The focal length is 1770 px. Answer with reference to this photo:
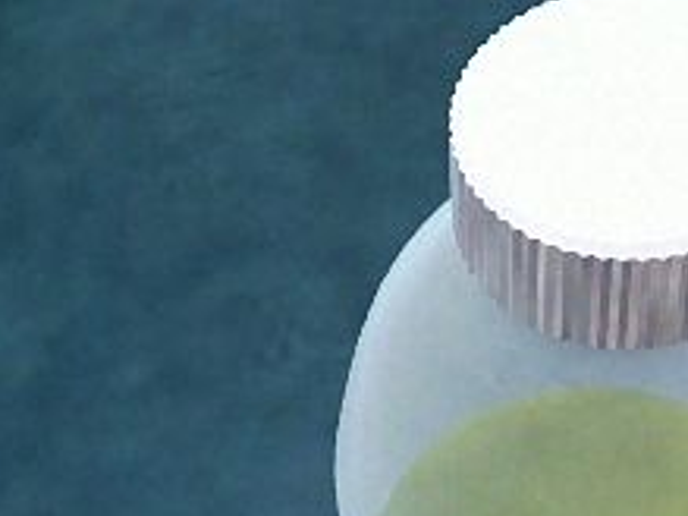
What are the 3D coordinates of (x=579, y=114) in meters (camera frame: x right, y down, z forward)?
(0.020, -0.012, 0.153)

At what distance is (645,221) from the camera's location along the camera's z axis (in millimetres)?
146

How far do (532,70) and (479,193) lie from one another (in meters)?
0.01

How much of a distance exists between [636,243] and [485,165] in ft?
0.05

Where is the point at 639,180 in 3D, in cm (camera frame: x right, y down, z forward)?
(2.4, -0.6, 14.9)

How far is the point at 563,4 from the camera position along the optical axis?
0.16 metres

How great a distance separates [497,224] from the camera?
0.15 metres

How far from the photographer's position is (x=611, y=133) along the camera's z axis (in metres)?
0.15

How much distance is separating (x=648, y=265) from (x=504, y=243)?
1.2cm

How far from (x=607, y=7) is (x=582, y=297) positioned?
0.03 metres

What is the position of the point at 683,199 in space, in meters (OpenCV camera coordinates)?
(0.027, -0.005, 0.147)

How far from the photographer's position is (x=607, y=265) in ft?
0.48

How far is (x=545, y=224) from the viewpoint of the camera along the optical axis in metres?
0.15

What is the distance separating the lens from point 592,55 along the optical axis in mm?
157

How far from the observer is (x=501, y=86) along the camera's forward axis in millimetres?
156

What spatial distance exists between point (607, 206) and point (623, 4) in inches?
0.88

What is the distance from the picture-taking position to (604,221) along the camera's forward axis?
147mm
